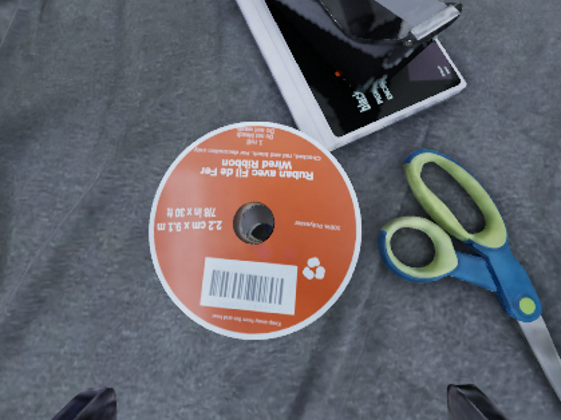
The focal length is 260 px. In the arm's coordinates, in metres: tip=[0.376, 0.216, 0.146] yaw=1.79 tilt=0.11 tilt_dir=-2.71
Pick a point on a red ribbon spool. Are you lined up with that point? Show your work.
Red ribbon spool: at (291, 260)
Going straight down, the gripper lands at: (287, 300)
Gap right in the image ≈ 0.003 m
Gap up in the image ≈ 0.034 m
Image right, in the arm's axes = (cos(yaw), sin(yaw)) = (cos(1.79), sin(1.79)) = (-0.217, 0.976)
Image up, in the arm's axes = (-sin(yaw), cos(yaw)) = (-0.976, -0.217)
Move = gap right * image right + gap up * image up = 0.003 * (-0.217, 0.976) + 0.034 * (-0.976, -0.217) = (-0.034, -0.004) m
Goal = tip + move = (0.376, 0.216) + (-0.034, -0.004) = (0.342, 0.212) m
Length of the move = sqrt((-0.034)^2 + (-0.004)^2) = 0.034 m
Lined up (within 0.02 m)? 0.034 >= 0.02, so no
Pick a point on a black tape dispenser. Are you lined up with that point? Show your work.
Black tape dispenser: at (356, 40)
Going straight down, the gripper lands at: (287, 300)
Gap right in the image ≈ 0.039 m
Gap up in the image ≈ 0.152 m
Image right, in the arm's axes = (cos(yaw), sin(yaw)) = (cos(1.79), sin(1.79)) = (-0.217, 0.976)
Image up, in the arm's axes = (-sin(yaw), cos(yaw)) = (-0.976, -0.217)
Move = gap right * image right + gap up * image up = 0.039 * (-0.217, 0.976) + 0.152 * (-0.976, -0.217) = (-0.157, 0.005) m
Goal = tip + move = (0.376, 0.216) + (-0.157, 0.005) = (0.219, 0.221) m
Length of the move = sqrt((-0.157)^2 + 0.005^2) = 0.157 m
Lined up (within 0.02 m)? 0.157 >= 0.02, so no
